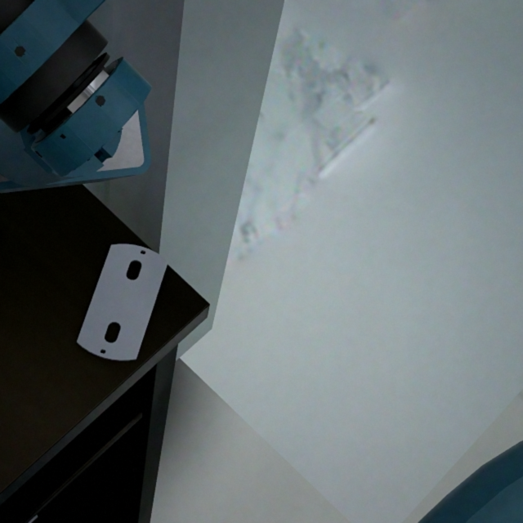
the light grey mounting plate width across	43mm
